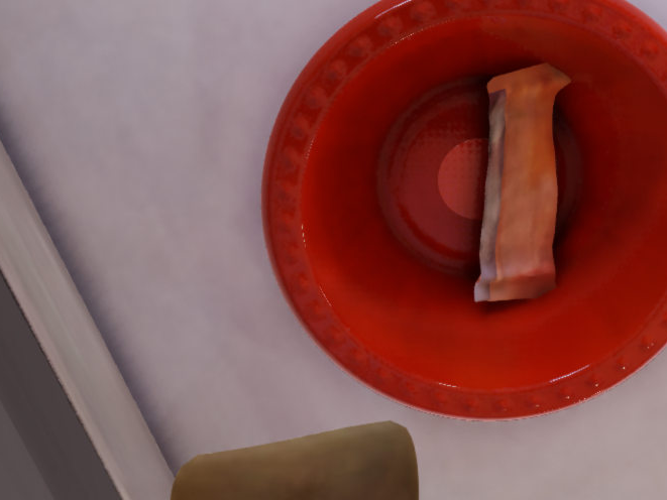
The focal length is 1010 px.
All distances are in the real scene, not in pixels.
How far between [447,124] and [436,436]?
12.4cm

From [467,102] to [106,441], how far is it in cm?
17.1

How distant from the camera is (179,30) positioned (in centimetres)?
35.9

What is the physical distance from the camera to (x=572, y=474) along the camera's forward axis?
0.404 m

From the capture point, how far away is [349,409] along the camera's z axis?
0.399 m

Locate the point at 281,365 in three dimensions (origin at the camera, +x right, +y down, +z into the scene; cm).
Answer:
(-2.0, 4.5, 39.4)

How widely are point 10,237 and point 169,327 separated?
0.271ft

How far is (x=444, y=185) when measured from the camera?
370 mm

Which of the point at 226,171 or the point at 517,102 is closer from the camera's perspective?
the point at 517,102

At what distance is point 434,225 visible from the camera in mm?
374

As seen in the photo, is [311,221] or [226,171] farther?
[226,171]

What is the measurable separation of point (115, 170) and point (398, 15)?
0.419 ft

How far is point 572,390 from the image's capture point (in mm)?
339

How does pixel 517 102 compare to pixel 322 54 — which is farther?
pixel 517 102

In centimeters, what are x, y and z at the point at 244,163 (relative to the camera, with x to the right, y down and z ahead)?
(-3.3, -3.2, 37.2)

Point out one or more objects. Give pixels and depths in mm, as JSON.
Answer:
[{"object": "small orange packet", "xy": [513, 138], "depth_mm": 354}]

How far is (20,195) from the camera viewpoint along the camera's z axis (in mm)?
349

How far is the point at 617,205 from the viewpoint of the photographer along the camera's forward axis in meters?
0.355
